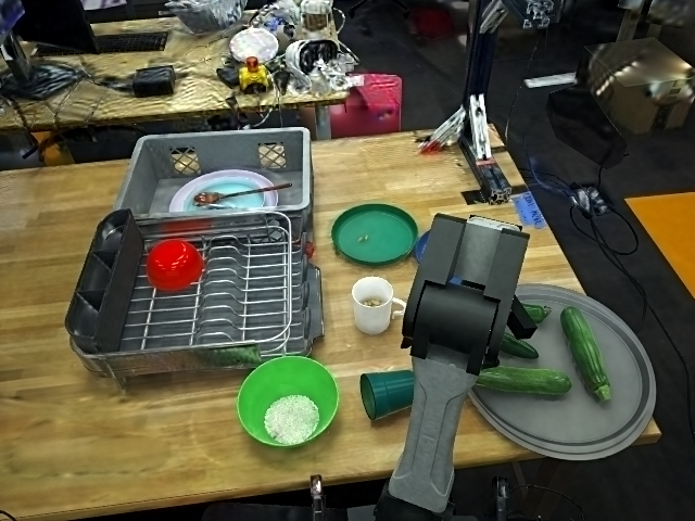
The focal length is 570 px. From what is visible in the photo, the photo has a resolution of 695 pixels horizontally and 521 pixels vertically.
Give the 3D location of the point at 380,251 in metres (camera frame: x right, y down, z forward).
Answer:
(0.070, -0.019, 1.203)

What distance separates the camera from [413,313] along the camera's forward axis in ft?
1.720

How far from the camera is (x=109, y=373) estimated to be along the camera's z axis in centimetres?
93.8

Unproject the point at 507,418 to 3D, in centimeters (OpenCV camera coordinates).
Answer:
(25.9, 25.5, 92.5)

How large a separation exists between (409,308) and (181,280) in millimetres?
663

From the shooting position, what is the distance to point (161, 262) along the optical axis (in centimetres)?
106.8

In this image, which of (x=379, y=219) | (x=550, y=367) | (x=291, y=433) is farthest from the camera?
(x=379, y=219)

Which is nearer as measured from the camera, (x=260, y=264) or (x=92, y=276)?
(x=92, y=276)

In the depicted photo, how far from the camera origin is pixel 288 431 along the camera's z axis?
2.992ft

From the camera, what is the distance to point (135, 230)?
1.104 meters

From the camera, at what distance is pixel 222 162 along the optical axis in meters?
1.376

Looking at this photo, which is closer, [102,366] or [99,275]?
[102,366]

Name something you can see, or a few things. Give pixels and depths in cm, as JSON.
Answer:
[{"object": "green plate", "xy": [390, 239], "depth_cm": 122.7}, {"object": "bright green bowl", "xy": [277, 385], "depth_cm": 95.7}, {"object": "red bowl", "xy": [177, 270], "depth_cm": 106.7}, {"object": "green vegetable", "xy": [570, 321], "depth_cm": 101.1}, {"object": "dark green cup", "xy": [387, 392], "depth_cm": 89.4}]

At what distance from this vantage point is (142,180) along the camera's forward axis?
1.293 metres

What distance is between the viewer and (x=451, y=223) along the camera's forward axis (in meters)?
0.543

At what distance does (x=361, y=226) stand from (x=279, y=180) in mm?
258

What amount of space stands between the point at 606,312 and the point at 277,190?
75.6 centimetres

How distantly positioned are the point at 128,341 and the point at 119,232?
0.228 meters
